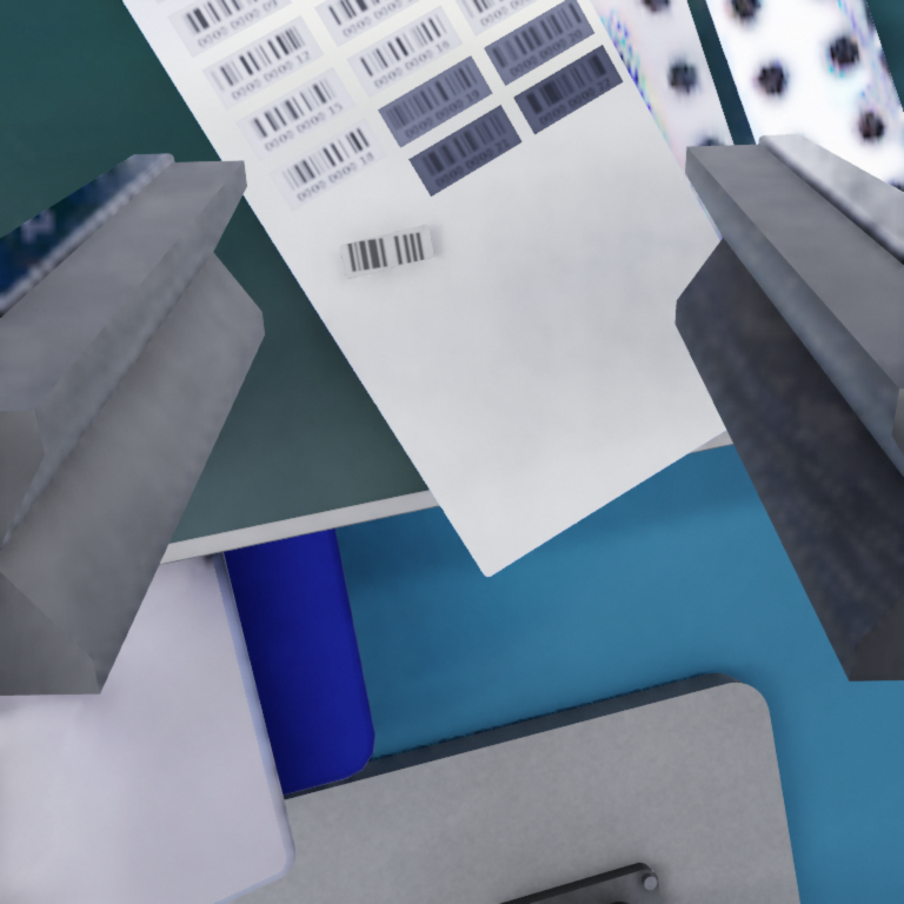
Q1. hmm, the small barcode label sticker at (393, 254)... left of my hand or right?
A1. left

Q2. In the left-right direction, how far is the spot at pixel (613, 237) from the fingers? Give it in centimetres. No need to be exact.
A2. right: 3 cm

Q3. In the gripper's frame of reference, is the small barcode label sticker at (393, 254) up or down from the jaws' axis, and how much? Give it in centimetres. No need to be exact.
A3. down: 3 cm

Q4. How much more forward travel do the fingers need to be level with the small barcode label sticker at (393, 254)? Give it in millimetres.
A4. 90 mm

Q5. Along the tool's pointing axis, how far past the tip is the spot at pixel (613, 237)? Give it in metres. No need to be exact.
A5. 0.10 m

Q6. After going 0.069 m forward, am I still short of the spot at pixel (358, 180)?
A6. yes

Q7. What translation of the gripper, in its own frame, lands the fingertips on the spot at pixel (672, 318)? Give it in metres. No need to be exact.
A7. right: 0.04 m, down: 0.05 m, forward: 0.10 m

